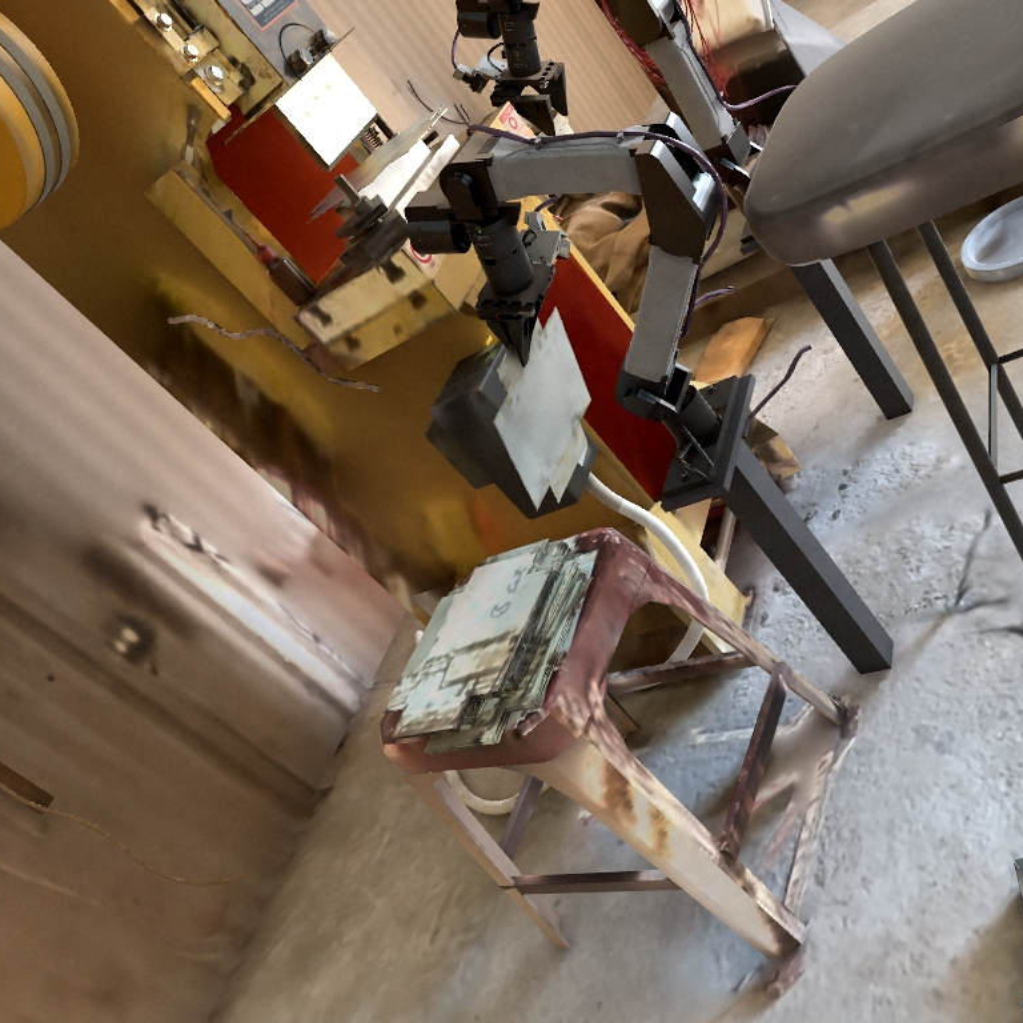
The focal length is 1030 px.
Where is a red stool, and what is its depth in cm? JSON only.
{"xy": [574, 746], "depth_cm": 120.4}
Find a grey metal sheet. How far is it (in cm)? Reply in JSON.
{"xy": [537, 438], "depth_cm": 140.8}
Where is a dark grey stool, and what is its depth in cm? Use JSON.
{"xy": [962, 108], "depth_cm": 102.6}
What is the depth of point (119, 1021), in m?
1.883
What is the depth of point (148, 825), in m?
2.032
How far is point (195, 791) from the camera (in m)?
2.130
